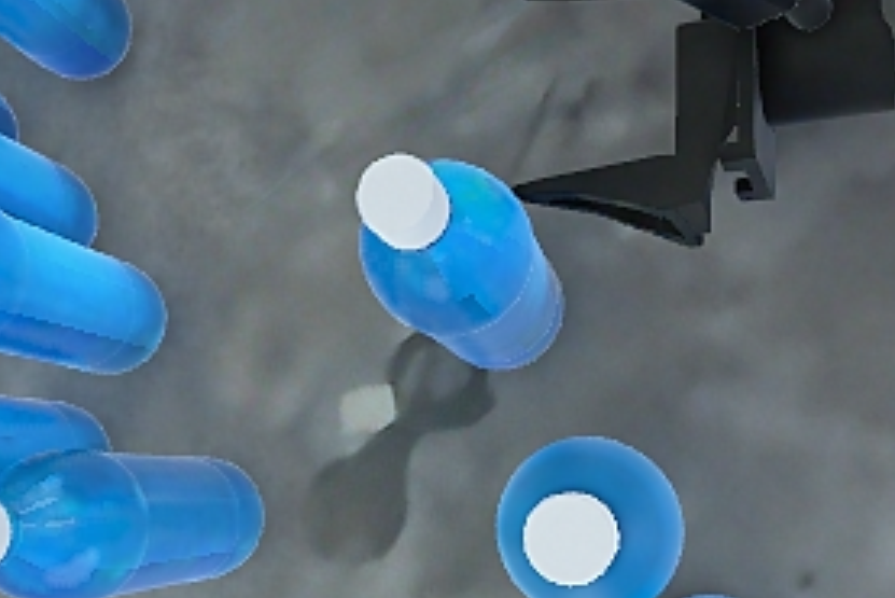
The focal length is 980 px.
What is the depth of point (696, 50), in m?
0.361
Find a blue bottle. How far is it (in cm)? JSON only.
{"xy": [512, 282], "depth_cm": 42.0}
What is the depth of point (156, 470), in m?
0.516
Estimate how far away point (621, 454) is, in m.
0.390
